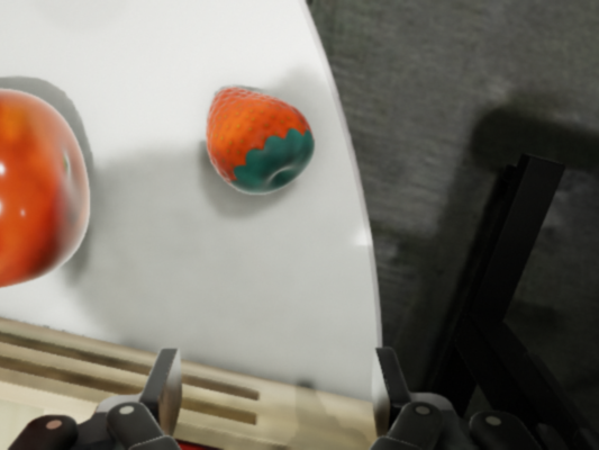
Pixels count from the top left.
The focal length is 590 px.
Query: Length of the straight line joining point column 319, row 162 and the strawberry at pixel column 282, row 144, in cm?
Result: Approx. 5 cm
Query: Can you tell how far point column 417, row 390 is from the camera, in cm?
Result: Approx. 113 cm
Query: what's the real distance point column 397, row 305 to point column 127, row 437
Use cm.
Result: Approx. 96 cm
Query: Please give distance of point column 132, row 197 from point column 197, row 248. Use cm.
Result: Approx. 4 cm
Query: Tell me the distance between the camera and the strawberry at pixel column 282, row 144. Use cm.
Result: Approx. 23 cm
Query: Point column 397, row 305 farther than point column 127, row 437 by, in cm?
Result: Approx. 93 cm
